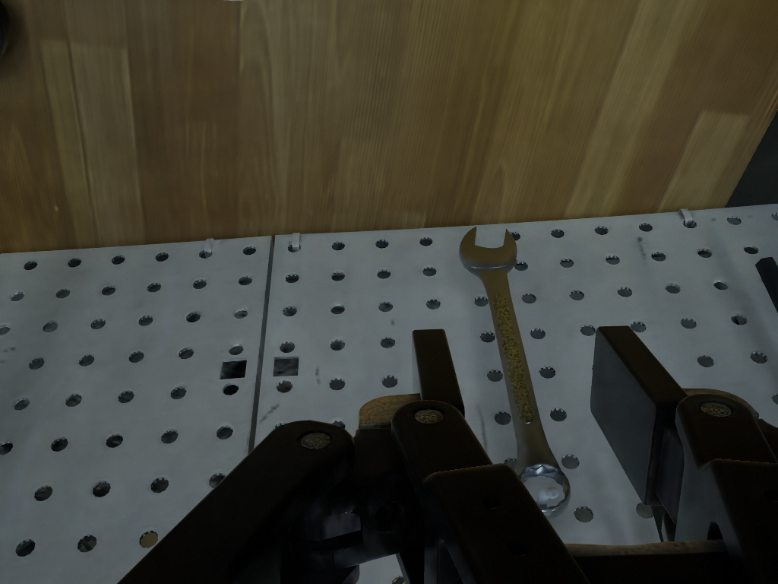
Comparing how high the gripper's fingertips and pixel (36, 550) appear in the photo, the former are higher.
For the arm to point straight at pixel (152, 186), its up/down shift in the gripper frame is 0.7 in down.
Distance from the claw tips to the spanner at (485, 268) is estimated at 7.8 in.
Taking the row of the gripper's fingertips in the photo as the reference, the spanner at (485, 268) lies above it.
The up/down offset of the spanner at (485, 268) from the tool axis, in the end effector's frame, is 1.6 in down.
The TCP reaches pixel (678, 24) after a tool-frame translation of 4.7 in right, 2.7 in up and 9.3 in forward.
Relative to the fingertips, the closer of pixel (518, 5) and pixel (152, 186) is pixel (518, 5).
